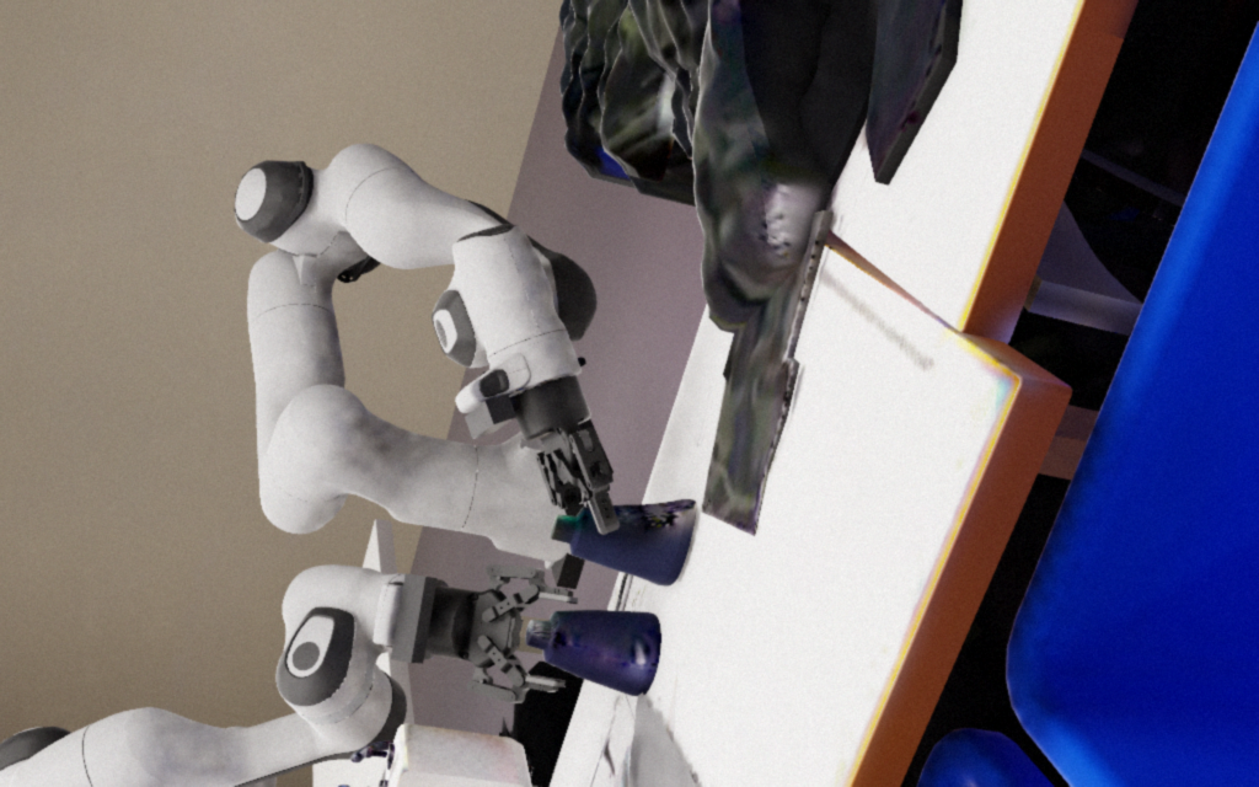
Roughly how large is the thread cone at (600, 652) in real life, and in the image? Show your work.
True size ≈ 12.3 cm
Endpoints: (542, 650), (659, 654)
Size in the image = sqrt((659 - 542)^2 + (654 - 650)^2) = 117 px
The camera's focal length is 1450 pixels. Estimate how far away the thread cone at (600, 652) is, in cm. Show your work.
Distance from the camera = focal length * true size / size in the image = 1450 * 12.3 / 117 = 152.4 cm
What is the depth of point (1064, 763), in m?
1.06
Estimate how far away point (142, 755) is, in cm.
154.5
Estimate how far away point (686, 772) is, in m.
1.37
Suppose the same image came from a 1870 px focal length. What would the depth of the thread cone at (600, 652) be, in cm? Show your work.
Distance from the camera = focal length * true size / size in the image = 1870 * 12.3 / 117 = 196.6 cm
